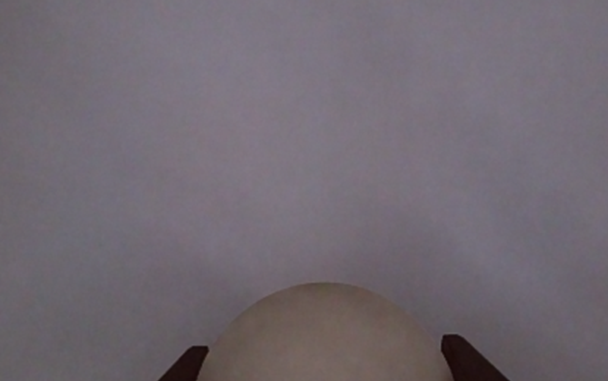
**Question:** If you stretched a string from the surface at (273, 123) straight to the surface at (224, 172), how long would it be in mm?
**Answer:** roughly 18 millimeters

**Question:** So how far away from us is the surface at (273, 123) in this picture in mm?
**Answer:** roughly 171 millimeters

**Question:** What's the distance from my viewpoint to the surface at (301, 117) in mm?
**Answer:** roughly 171 millimeters

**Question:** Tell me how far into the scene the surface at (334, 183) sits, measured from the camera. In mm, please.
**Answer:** roughly 168 millimeters

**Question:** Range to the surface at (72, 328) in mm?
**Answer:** roughly 165 millimeters

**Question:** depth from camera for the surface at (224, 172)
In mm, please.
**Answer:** roughly 169 millimeters

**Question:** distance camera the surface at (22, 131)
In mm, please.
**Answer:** roughly 173 millimeters

